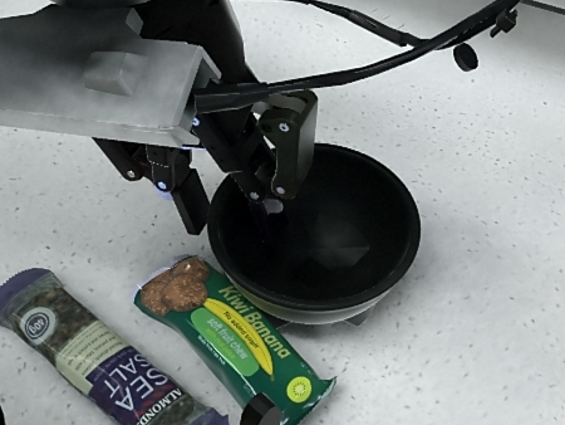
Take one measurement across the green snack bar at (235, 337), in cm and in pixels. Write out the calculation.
True span ~ 4.3 cm
Edges: (207, 367), (260, 311)
Span in the image = sqrt((260 - 207)**2 + (367 - 311)**2) = 77 px
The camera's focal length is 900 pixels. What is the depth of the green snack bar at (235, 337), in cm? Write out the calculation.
Distance from the camera = focal length * true span / span in the image = 900 * 4.3 / 77 = 50.3 cm
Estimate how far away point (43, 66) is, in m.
0.36
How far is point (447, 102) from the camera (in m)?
0.70
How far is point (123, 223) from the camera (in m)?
0.58
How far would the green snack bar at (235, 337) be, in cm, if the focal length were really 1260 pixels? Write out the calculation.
Distance from the camera = focal length * true span / span in the image = 1260 * 4.3 / 77 = 70.4 cm
